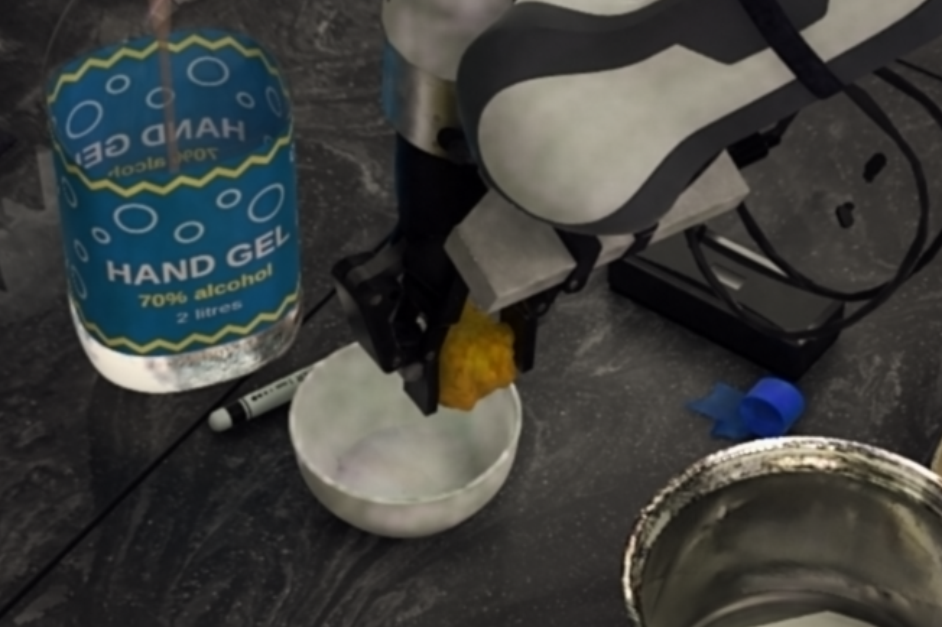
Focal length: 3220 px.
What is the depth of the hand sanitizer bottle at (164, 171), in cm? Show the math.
True size ≈ 11.8 cm
Opposite edges: (56, 185), (294, 155)
Apparent size = √((294 - 56)² + (185 - 155)²) = 240 px
Depth = focal length × true size / apparent size = 3220 × 11.8 / 240 = 158.3 cm
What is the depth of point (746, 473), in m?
1.516
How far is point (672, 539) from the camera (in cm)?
151.0
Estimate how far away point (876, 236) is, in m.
1.756
